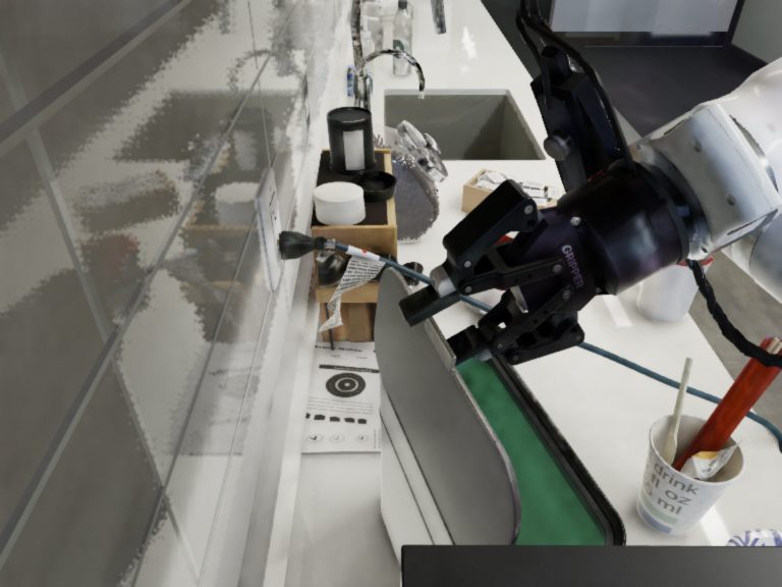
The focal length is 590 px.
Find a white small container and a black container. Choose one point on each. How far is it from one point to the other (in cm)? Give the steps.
White small container: at (346, 209), depth: about 76.5 cm
Black container: at (354, 139), depth: about 87.2 cm
Gap across the image: about 11.8 cm
Depth gap = 87.2 - 76.5 = 10.7 cm
Straight-line distance = sqrt(gap across the image^2 + depth gap^2) = sqrt(11.8^2 + 10.7^2) = 15.9 cm
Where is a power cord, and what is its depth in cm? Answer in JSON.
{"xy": [366, 262], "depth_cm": 66.7}
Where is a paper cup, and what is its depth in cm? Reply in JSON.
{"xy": [678, 493], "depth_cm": 58.8}
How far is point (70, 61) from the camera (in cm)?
23.3
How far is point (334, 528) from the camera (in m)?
0.65
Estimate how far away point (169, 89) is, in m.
0.34
